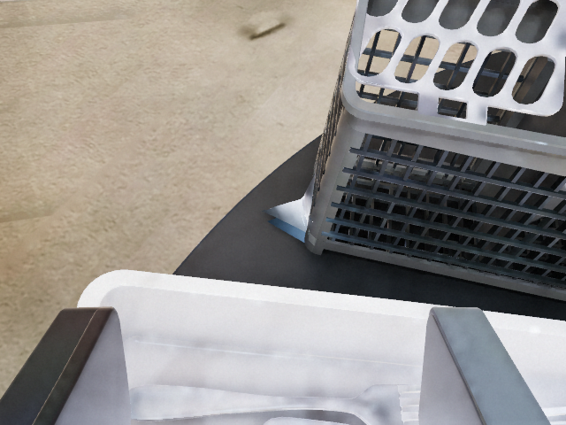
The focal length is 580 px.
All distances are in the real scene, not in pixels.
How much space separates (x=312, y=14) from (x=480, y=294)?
1.438 m

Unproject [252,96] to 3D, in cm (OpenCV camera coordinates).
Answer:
(-7.5, -28.3, 142.6)

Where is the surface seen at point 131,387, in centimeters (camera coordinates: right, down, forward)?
(-7.3, 8.4, 27.9)

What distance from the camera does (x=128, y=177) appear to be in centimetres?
124.8

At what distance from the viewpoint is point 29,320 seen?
104.5 cm

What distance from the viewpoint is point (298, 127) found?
1382 millimetres

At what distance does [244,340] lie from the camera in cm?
29.1

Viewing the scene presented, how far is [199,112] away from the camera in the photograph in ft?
4.523

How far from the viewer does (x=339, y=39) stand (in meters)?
1.586

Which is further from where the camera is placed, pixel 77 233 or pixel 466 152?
pixel 77 233

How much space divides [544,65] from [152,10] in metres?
1.469

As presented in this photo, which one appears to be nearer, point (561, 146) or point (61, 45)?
point (561, 146)

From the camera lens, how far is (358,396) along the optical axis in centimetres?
28.3

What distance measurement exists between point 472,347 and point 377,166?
29.7cm

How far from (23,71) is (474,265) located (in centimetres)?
135.6

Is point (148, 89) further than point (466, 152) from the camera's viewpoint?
Yes

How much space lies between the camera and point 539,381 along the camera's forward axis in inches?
11.87
